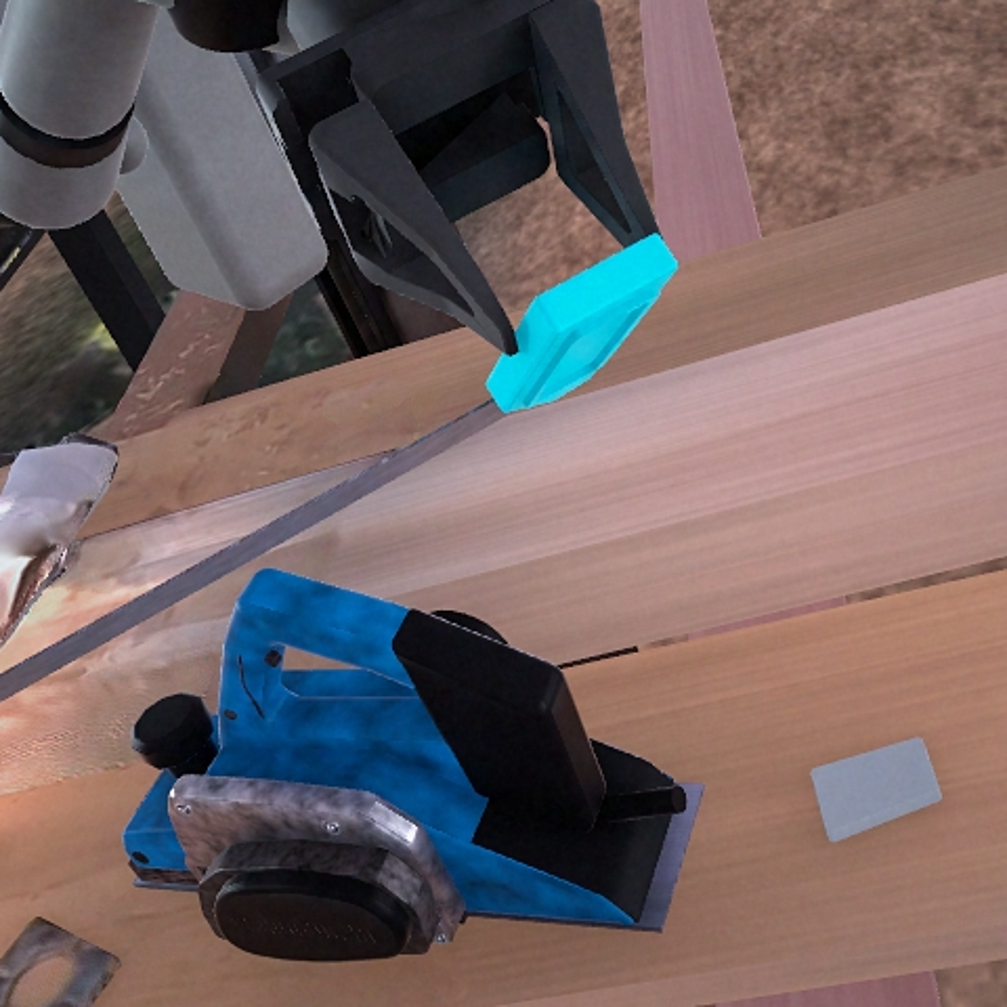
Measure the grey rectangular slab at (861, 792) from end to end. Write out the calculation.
Real span ≈ 4.9 cm
Endpoints: (820, 806), (933, 768)
Span in pixels = √((933 − 820)² + (806 − 768)²) = 119 px
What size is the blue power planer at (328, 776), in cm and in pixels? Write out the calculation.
Real span ≈ 26.1 cm
Endpoints: (132, 731), (683, 859)
Span in pixels = √((683 − 132)² + (859 − 731)²) = 566 px
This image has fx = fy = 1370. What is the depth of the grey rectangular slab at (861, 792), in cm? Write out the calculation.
Depth = focal length × real span / span in pixels = 1370 × 4.9 / 119 = 56.4 cm
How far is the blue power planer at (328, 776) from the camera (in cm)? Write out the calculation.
Depth = focal length × real span / span in pixels = 1370 × 26.1 / 566 = 63.2 cm
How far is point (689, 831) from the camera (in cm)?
58.9
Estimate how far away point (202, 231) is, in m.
1.087
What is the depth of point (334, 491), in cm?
41.5
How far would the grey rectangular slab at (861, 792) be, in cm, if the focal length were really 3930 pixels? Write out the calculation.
Depth = focal length × real span / span in pixels = 3930 × 4.9 / 119 = 161.8 cm
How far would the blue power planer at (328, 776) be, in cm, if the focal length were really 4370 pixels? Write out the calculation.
Depth = focal length × real span / span in pixels = 4370 × 26.1 / 566 = 201.5 cm
